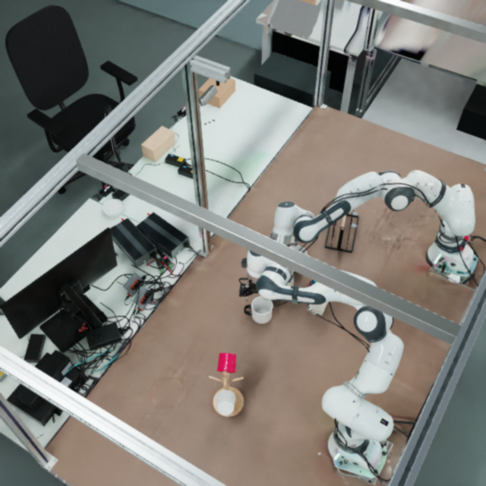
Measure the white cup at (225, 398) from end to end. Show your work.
Actual span ~ 9.5 cm
Endpoints: (222, 414), (227, 389)
Span in the image = sqrt((227 - 222)**2 + (414 - 389)**2) = 25 px
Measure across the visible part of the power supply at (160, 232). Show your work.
Actual span ~ 24.8 cm
Endpoints: (143, 220), (183, 249)
Span in the image = sqrt((183 - 143)**2 + (249 - 220)**2) = 49 px
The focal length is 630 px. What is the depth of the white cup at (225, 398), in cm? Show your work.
Depth = focal length * actual span / span in the image = 630 * 9.5 / 25 = 239.4 cm
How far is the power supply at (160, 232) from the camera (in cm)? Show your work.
Depth = focal length * actual span / span in the image = 630 * 24.8 / 49 = 318.9 cm
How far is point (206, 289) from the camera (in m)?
2.908
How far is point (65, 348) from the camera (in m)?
2.739
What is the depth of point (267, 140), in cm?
350.6
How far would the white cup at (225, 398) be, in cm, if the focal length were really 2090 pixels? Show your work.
Depth = focal length * actual span / span in the image = 2090 * 9.5 / 25 = 794.2 cm
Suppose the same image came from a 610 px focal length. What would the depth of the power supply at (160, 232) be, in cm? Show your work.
Depth = focal length * actual span / span in the image = 610 * 24.8 / 49 = 308.7 cm
